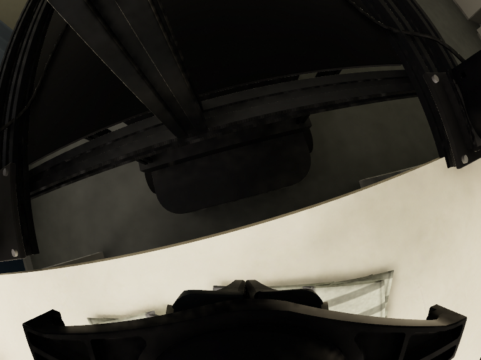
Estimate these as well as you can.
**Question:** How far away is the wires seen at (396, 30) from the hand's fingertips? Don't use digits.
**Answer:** Three hundred thirty millimetres.

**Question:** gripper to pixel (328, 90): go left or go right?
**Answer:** Right.

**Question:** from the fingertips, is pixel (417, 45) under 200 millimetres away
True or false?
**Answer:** False.

